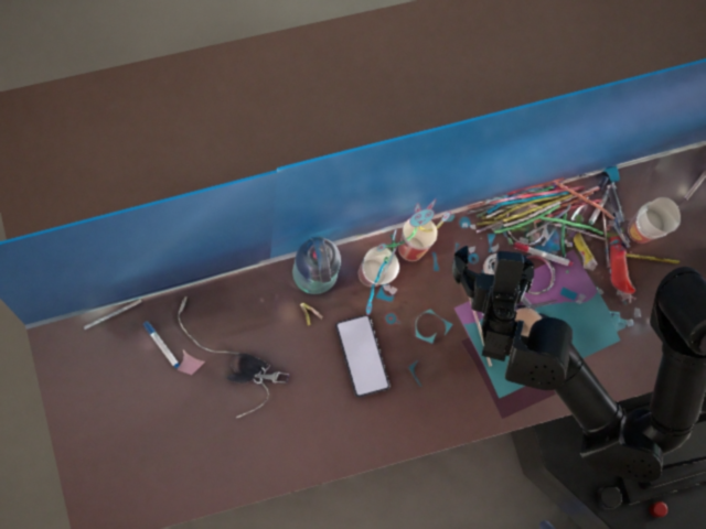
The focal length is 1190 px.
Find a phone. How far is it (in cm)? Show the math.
Position in the image: (360, 336)
Opposite edges: (351, 318), (373, 393)
Apparent size = √((373 − 351)² + (393 − 318)²) = 78 px
True size ≈ 16.0 cm
Depth = focal length × true size ÷ apparent size = 1190 × 16.0 ÷ 78 = 244.1 cm
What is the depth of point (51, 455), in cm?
307.2
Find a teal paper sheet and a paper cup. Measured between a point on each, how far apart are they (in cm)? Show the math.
Teal paper sheet: at (596, 317), depth ≈ 251.7 cm
Paper cup: at (654, 226), depth ≈ 252.3 cm
Difference across the image ≈ 23.0 cm
Depth difference = 252.3 − 251.7 = 0.6 cm
Distance = √(difference across the image² + depth difference²) = √(23.0² + 0.6²) = 23.0 cm
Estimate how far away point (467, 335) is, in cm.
248.5
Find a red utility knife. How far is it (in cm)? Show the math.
Position in the image: (619, 274)
Opposite edges: (613, 245), (625, 292)
Apparent size = √((625 − 613)² + (292 − 245)²) = 49 px
True size ≈ 10.4 cm
Depth = focal length × true size ÷ apparent size = 1190 × 10.4 ÷ 49 = 252.6 cm
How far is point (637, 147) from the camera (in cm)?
249.9
